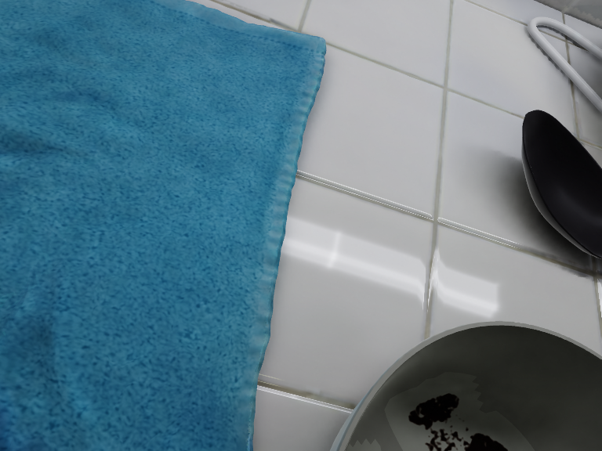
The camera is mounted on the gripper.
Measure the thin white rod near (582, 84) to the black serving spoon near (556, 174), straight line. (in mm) about 110 mm
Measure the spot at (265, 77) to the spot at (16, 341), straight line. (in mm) about 181 mm
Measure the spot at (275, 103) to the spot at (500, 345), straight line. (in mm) about 169 mm
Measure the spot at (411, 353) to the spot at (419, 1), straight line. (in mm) about 297 mm
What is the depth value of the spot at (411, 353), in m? about 0.132 m
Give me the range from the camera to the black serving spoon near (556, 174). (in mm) about 267 mm
